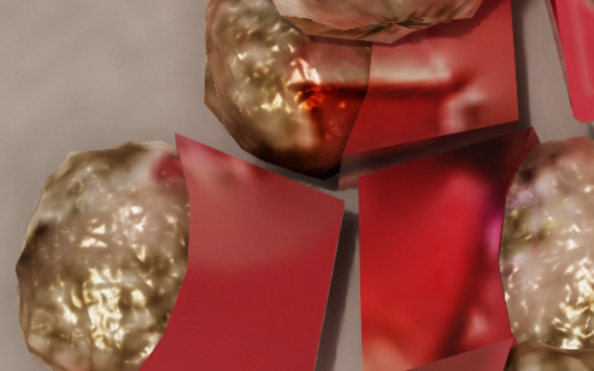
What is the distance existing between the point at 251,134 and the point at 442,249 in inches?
2.50

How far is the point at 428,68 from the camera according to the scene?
765mm

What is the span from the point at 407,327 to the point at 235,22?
3.88 inches

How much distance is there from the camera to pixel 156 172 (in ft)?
2.49

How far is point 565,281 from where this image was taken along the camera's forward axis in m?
0.74

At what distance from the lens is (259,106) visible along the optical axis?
762mm

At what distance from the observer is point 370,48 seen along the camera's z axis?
0.77 metres

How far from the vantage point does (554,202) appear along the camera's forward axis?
745 millimetres

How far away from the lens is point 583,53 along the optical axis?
29.66 inches

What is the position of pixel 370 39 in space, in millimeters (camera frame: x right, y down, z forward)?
(20, -40, 757)

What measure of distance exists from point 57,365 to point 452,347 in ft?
0.36

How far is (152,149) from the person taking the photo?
0.77 meters

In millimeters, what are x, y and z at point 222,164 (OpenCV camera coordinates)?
(-21, -6, 762)

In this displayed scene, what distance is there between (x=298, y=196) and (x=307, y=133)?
18mm
